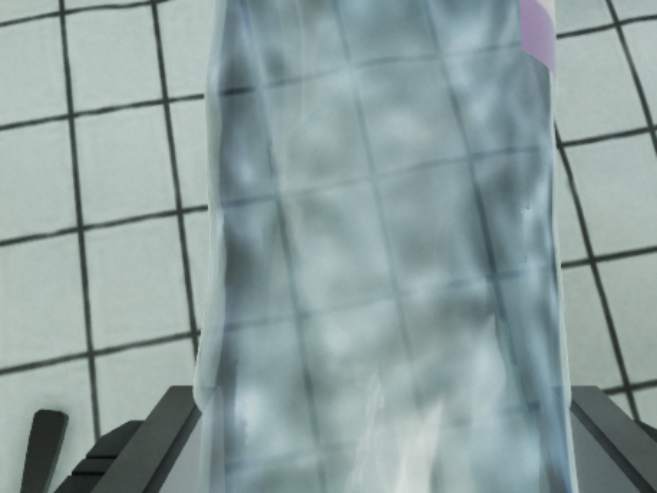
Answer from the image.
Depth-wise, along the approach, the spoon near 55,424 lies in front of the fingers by 5 inches.
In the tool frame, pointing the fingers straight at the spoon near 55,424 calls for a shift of 4 inches left and 2 inches down.
